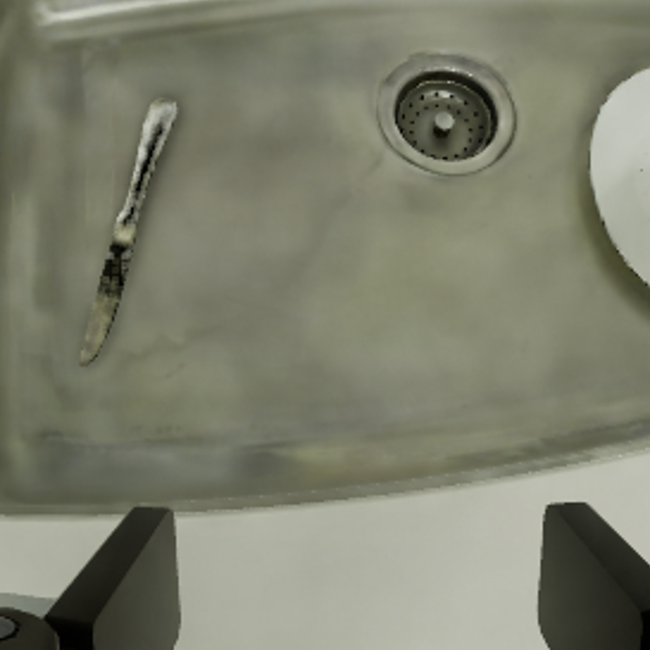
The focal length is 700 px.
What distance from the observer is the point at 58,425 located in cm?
46.8

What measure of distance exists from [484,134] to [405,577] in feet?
1.250

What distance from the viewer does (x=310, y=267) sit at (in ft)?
1.638

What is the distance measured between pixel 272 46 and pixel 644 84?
315 mm

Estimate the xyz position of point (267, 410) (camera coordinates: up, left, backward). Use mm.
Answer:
(-59, 39, -473)

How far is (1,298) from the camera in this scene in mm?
471

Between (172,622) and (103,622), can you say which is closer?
(103,622)

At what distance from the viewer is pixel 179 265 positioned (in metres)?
0.499

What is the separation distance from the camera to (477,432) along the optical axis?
464mm

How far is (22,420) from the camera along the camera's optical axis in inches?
18.17

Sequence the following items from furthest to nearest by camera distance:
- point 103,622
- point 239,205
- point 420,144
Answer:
point 420,144 → point 239,205 → point 103,622

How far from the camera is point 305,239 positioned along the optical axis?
1.657ft

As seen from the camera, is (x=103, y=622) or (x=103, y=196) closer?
(x=103, y=622)

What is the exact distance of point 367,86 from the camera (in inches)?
21.25

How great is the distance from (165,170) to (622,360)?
14.66 inches

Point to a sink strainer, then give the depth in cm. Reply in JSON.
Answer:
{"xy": [415, 125], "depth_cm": 56.9}

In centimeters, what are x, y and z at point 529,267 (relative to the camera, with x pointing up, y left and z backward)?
(4.0, -15.1, -49.9)

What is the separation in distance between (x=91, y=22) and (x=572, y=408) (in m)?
0.497

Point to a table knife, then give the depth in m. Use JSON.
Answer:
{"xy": [139, 184], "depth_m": 0.507}
